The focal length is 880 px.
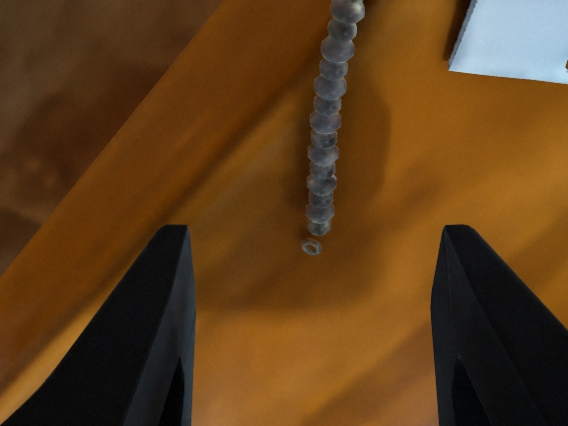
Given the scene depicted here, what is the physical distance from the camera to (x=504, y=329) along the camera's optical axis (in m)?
0.08

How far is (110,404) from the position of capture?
0.07 m

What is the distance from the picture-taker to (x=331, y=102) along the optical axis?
10.8cm

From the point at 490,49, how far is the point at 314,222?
0.111 feet

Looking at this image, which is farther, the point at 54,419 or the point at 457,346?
the point at 457,346

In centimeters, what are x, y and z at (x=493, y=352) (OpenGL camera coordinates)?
(1.8, -1.2, -7.8)

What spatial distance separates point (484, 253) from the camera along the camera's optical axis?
0.09 meters

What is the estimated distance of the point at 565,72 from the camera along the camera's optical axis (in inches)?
4.22

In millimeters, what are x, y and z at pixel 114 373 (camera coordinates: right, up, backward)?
(-13, -13, -70)

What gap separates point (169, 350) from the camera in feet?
0.27

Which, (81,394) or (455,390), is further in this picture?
(455,390)

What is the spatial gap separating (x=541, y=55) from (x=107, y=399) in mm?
67

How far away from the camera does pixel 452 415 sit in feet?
0.31

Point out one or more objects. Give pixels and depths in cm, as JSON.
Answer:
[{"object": "grey bead bracelet", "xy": [319, 219], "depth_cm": 12.1}]

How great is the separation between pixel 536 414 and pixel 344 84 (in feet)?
0.17

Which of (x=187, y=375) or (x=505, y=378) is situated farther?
(x=187, y=375)

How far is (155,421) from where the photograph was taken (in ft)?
0.26

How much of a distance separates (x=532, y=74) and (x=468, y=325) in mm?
37
